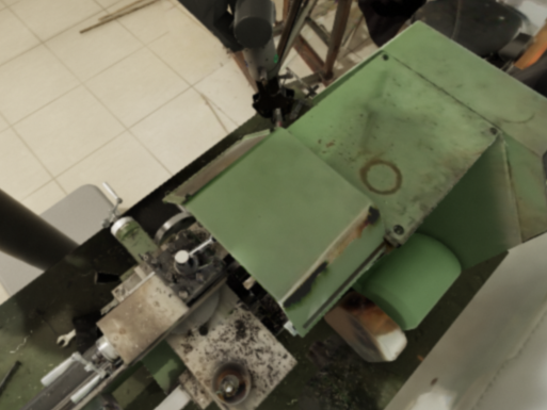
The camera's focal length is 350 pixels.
Q: Does the point at (232, 86) sit beyond the 300 centimeters mark from the camera?
A: No.
Q: Measure the straight-line distance from the point at (203, 408) to the point at (210, 278). In cm, please. Digits only.
A: 18.6
Q: What depth would a depth sensor at the camera report for the green lathe at (369, 131)? In cm, please. Digits only.
A: 39.6
Q: Give me the depth of the green chuck guard at (310, 217). In cm, please. Digits only.
A: 31.5
Q: the point at (203, 408) further from lens than the point at (402, 285)
A: No.
